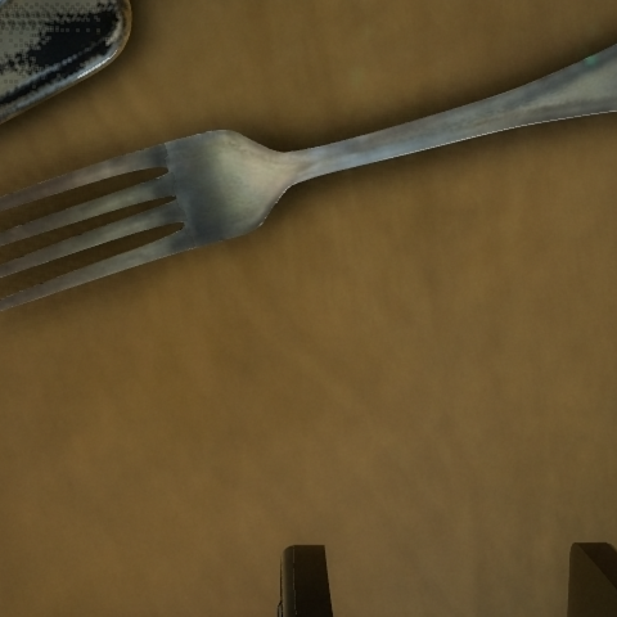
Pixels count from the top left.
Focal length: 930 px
Gripper-view vertical move to the silver fork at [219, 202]: up
TCP vertical move in camera frame for pixel [386, 309]: up
pixel [555, 410] relative offset (hand frame): 4.7 cm right, 1.0 cm up and 8.6 cm forward
the silver fork L/R of the jaws: left
end effector to the silver fork axial: 6.9 cm
remaining gripper advance to pixel [386, 309]: 7.9 cm
left/right shift for pixel [386, 309]: 0.1 cm left
